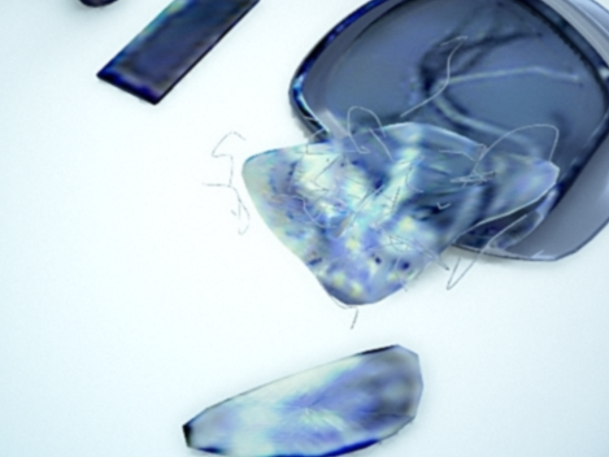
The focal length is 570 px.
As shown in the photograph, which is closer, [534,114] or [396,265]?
[396,265]

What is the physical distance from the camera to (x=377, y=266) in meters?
0.25

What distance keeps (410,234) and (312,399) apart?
0.259ft

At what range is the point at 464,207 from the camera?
0.804ft

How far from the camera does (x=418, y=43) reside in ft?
1.01

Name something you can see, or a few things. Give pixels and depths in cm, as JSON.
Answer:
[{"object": "small dark card", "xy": [165, 40], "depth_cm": 32.5}]

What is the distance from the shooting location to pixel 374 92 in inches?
11.62

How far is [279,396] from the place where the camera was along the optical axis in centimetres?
22.8

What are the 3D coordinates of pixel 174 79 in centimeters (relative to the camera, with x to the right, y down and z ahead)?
(-7.2, -8.3, 31.1)

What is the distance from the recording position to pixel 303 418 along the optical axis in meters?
0.22

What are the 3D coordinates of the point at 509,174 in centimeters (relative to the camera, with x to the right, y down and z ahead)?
(8.3, -2.2, 24.4)

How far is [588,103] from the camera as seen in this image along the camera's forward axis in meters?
0.28

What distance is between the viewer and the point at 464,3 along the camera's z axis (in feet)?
1.04

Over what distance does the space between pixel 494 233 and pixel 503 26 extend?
121 mm

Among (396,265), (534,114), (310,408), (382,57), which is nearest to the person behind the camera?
(310,408)

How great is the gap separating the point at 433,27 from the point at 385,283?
149 mm

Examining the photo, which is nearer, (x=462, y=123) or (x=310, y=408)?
(x=310, y=408)

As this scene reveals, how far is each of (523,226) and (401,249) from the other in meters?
0.05
